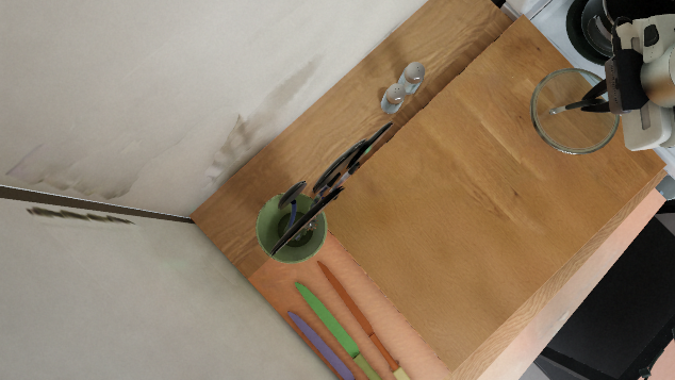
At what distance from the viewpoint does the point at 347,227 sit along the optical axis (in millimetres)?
838

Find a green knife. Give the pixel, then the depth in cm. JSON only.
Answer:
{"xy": [363, 365], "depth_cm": 81.9}

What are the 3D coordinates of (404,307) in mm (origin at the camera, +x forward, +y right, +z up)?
(824, 133, -235)

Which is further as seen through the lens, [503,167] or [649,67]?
[503,167]

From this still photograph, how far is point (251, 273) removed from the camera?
84.4 cm

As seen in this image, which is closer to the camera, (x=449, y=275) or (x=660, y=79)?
(x=660, y=79)

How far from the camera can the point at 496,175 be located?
86.6cm

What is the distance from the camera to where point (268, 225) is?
78.5cm

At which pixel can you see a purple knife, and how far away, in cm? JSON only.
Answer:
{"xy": [339, 366], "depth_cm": 82.4}

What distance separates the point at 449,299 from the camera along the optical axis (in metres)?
0.830

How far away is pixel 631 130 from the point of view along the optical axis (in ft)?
2.138

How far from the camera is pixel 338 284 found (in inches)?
33.21

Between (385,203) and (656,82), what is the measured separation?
0.476 metres

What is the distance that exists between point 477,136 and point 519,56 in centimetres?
20.7

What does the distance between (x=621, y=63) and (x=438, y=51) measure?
1.295ft

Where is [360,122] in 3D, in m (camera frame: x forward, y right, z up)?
(0.894, 0.050, 0.146)

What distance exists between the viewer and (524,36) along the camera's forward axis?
2.980 feet

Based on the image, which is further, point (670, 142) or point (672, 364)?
point (672, 364)

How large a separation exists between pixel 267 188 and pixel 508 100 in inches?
21.73
